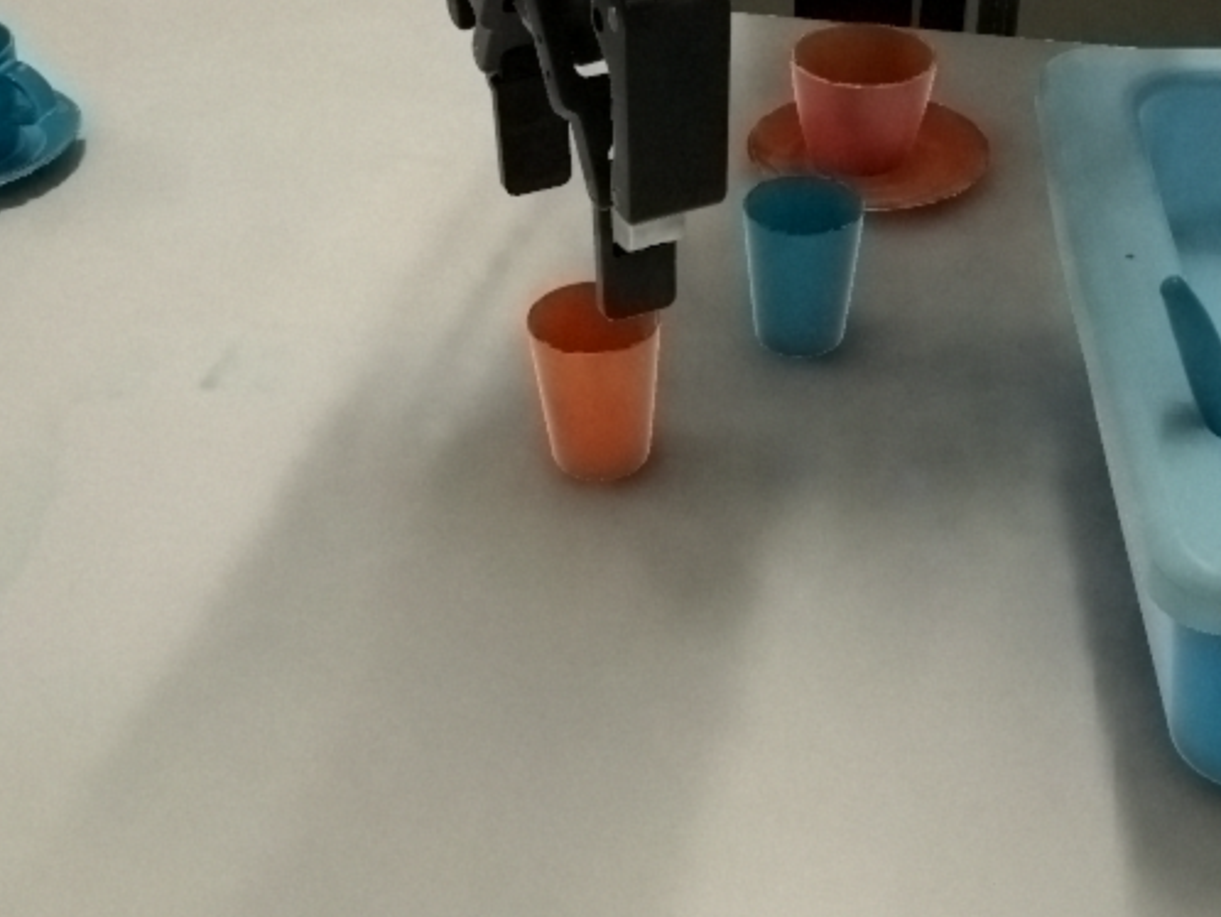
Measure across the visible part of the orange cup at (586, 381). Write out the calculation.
Real size ≈ 3.6 cm
Edge pixels: (536, 381), (654, 381)
Size in the image = 654 - 536 = 118 px
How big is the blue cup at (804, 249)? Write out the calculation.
Real size ≈ 6.3 cm
Edge pixels: (804, 174), (804, 357)
Size in the image = 357 - 174 = 183 px
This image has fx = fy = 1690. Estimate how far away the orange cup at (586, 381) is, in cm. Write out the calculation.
Depth = focal length · real size / size in the image = 1690 · 3.6 / 118 = 51.6 cm
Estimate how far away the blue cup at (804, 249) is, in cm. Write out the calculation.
Depth = focal length · real size / size in the image = 1690 · 6.3 / 183 = 58.2 cm
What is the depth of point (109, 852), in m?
0.429
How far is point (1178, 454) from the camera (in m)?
0.396
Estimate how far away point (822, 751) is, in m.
0.454
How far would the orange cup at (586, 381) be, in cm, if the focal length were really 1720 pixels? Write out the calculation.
Depth = focal length · real size / size in the image = 1720 · 3.6 / 118 = 52.5 cm
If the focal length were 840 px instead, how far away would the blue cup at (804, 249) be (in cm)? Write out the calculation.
Depth = focal length · real size / size in the image = 840 · 6.3 / 183 = 28.9 cm
